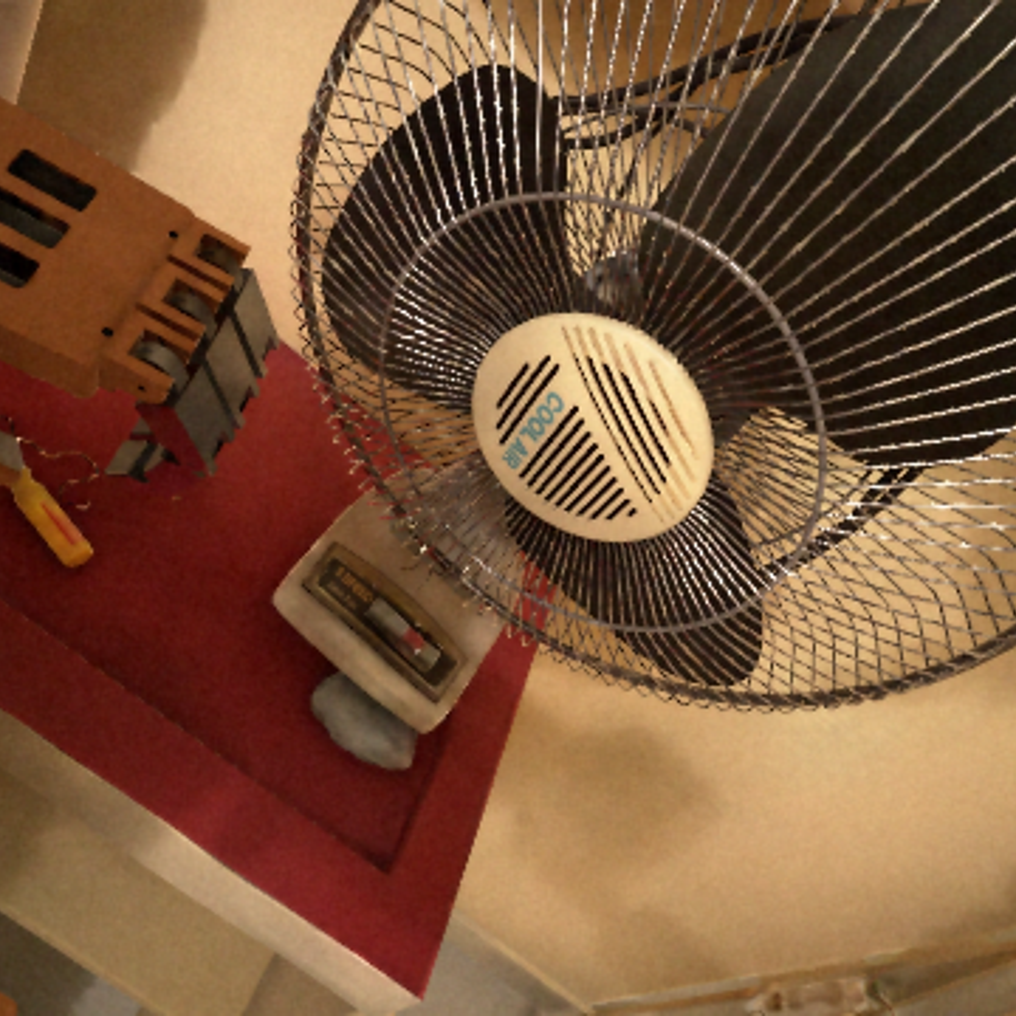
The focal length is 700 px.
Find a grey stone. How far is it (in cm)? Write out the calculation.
Pixel: (359, 735)
Opposite edges: (316, 689), (411, 764)
Size in the image = √((411 − 316)² + (764 − 689)²) = 121 px
Real size ≈ 9.3 cm
Depth = focal length × real size ÷ size in the image = 700 × 9.3 ÷ 121 = 53.8 cm
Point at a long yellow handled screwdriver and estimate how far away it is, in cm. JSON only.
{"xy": [60, 534], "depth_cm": 47.3}
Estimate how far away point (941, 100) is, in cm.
23.6
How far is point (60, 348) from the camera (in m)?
0.329
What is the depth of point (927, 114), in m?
0.240
